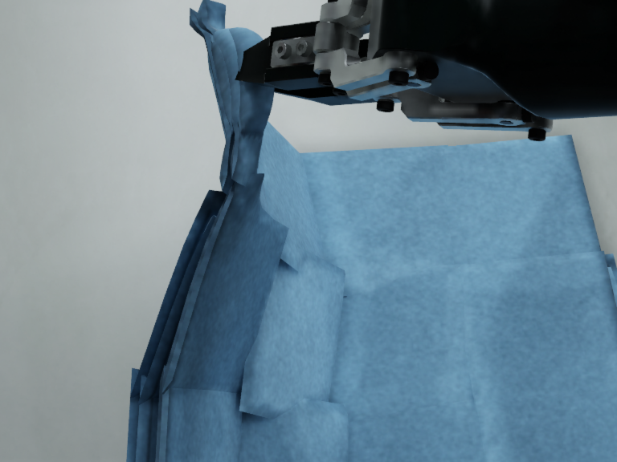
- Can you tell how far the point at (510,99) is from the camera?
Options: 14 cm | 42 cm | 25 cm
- 42 cm
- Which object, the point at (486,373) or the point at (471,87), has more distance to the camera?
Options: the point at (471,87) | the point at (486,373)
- the point at (486,373)
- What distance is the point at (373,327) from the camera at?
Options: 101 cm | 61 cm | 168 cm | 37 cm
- 61 cm
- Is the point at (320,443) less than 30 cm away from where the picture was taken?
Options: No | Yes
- No
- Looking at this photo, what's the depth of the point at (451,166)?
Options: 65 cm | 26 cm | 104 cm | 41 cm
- 65 cm
